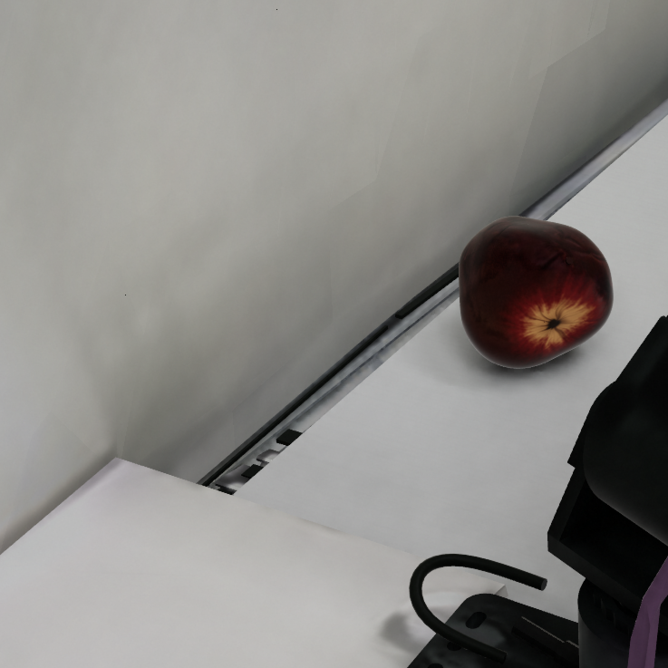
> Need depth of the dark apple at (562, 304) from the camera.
1.28 meters or so.
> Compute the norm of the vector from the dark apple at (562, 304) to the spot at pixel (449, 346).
About 0.08 meters, straight-line.
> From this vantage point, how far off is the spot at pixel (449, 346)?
Around 1.34 meters.
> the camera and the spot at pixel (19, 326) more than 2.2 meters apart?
No.
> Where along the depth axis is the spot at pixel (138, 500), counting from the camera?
I'd estimate 1.22 meters.
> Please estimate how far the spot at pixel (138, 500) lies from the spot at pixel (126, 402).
Close to 0.05 meters.
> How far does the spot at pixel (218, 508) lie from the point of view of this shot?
It's roughly 1.21 meters from the lens.
